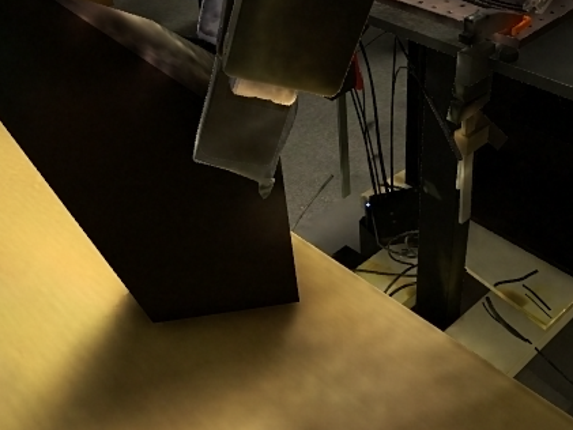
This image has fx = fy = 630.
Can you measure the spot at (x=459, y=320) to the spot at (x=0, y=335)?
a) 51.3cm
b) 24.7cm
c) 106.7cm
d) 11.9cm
c
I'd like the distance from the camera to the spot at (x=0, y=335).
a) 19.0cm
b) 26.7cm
b
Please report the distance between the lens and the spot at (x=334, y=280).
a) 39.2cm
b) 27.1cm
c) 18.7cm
b
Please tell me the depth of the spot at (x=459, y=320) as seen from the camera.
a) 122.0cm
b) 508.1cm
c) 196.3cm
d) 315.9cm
a
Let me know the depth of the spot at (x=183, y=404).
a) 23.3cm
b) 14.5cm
a
